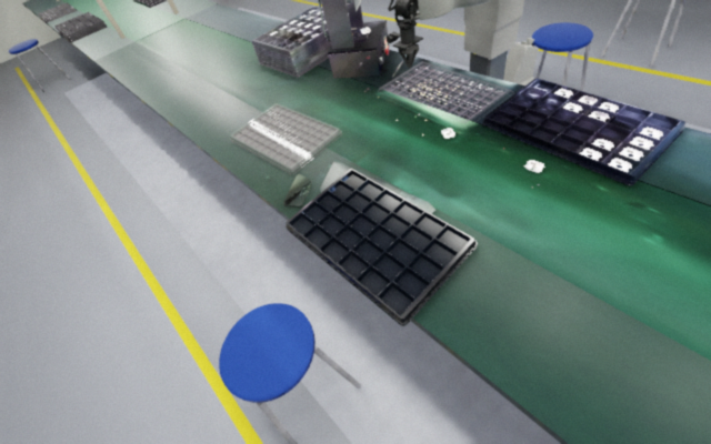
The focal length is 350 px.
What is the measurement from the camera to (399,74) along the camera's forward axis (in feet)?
5.047

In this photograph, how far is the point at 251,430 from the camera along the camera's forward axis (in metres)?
1.430

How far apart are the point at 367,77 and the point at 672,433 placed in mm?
1483

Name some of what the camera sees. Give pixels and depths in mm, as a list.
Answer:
- black tray [380,232]: 973 mm
- stool [267,354]: 1131 mm
- dark machine [348,60]: 1544 mm
- light grey tray [298,138]: 1340 mm
- gridded tray [466,119]: 1250 mm

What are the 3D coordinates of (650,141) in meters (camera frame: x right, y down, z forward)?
(0.835, -0.228, 1.002)

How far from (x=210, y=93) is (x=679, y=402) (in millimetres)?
1963

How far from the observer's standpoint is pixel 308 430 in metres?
1.393

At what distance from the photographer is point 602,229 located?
0.882 m

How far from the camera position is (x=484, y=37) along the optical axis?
1.497m

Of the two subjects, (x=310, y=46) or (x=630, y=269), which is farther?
(x=310, y=46)

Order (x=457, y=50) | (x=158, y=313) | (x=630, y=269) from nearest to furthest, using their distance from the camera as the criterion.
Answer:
(x=630, y=269) < (x=158, y=313) < (x=457, y=50)

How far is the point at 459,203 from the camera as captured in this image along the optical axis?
101.9 cm

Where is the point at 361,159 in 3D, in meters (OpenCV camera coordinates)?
(0.021, -0.217, 1.224)

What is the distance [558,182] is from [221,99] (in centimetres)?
147.7

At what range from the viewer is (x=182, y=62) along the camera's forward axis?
208.8 centimetres

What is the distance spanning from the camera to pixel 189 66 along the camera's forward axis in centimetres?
203.7

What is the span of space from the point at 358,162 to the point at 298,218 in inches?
11.96

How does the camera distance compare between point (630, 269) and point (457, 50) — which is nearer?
point (630, 269)
